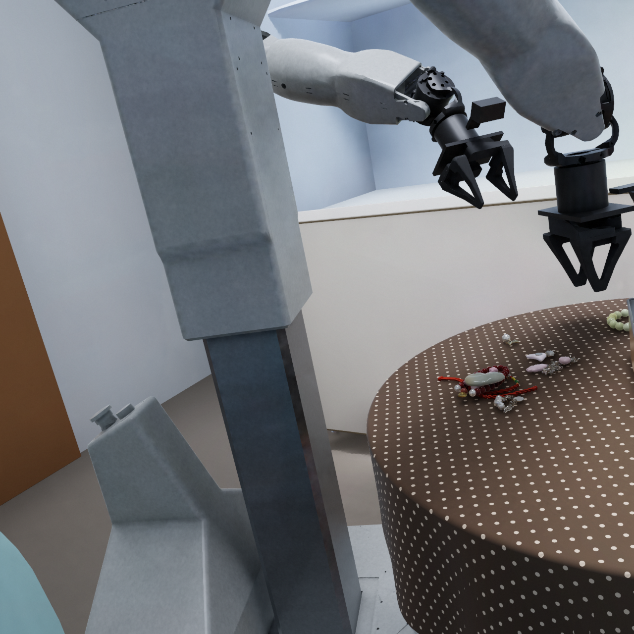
The charm bracelet near x=541, y=368 has a depth from the camera of 73.2 centimeters.
From the charm bracelet near x=541, y=368 to point x=502, y=20 it is 37.2 centimeters.
Seen from the camera, the pale green pendant near x=473, y=382 lies at a depth of 69.8 centimeters.
